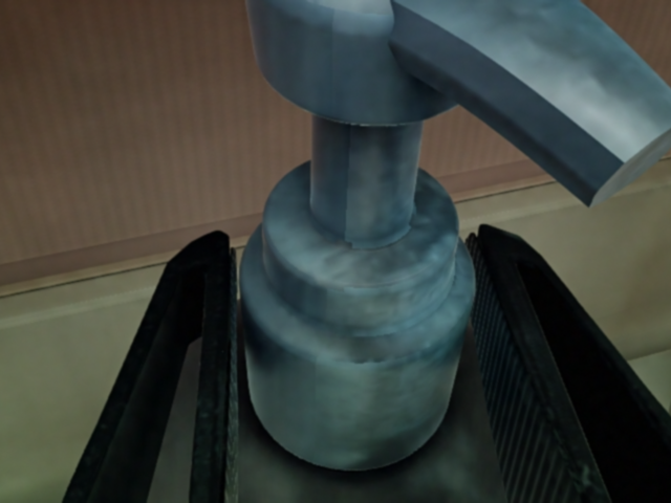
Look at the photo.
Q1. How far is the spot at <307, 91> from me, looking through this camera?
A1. Around 7.1 centimetres.

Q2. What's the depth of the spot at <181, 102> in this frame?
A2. Around 20.4 centimetres.

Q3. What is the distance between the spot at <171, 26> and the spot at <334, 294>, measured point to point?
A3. Around 11.9 centimetres.

